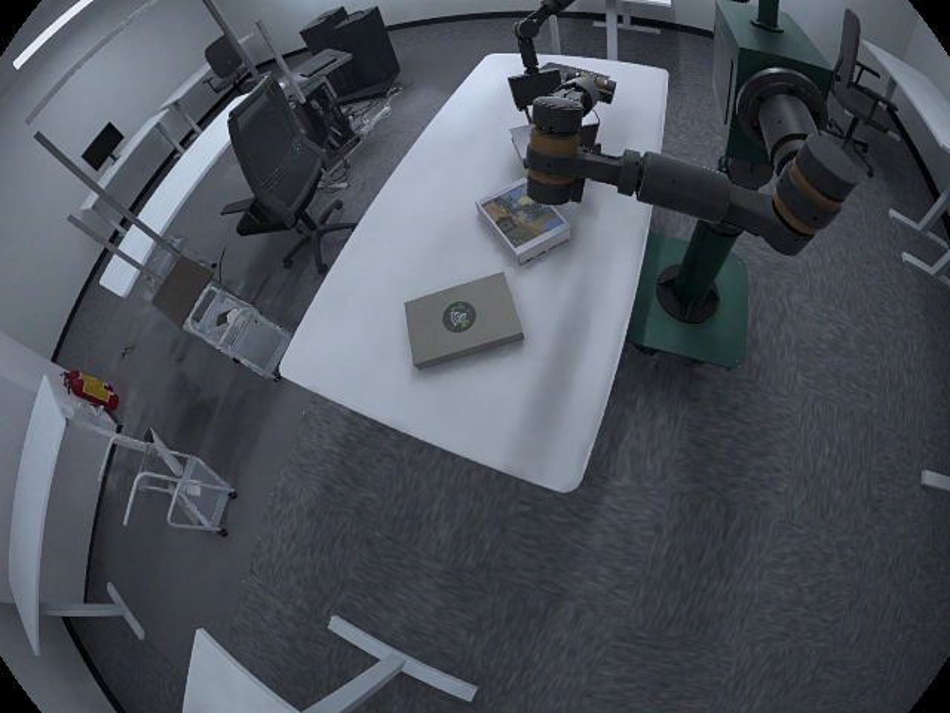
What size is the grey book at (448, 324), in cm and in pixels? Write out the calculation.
True size ≈ 24.3 cm
Edges: (408, 336), (515, 305)
Size in pixels = √((515 - 408)² + (336 - 305)²) = 111 px
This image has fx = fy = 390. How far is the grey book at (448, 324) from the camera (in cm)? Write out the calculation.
Depth = focal length · true size / size in pixels = 390 · 24.3 / 111 = 85.4 cm
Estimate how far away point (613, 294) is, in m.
0.81
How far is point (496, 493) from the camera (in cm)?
138.8
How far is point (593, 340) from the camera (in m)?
0.79
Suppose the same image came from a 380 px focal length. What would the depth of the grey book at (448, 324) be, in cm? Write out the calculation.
Depth = focal length · true size / size in pixels = 380 · 24.3 / 111 = 83.2 cm
